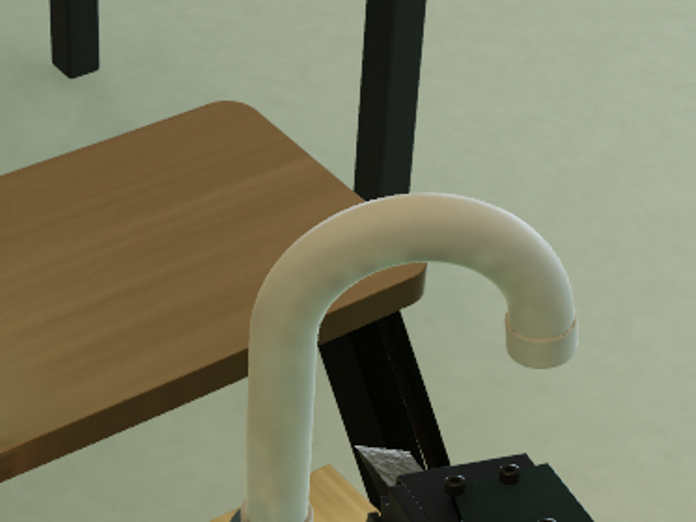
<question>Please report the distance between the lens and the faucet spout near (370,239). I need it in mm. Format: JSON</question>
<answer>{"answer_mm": 610}</answer>
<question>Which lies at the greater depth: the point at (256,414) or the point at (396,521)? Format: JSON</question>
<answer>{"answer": "point at (256,414)"}</answer>
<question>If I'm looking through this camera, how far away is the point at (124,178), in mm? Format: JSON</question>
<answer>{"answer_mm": 903}</answer>
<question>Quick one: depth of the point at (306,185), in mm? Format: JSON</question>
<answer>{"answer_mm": 906}</answer>
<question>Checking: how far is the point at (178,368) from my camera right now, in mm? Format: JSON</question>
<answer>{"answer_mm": 814}</answer>
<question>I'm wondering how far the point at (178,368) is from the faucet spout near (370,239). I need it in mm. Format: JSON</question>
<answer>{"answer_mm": 220}</answer>
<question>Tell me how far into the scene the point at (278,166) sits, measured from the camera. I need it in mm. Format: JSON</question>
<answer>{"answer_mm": 915}</answer>
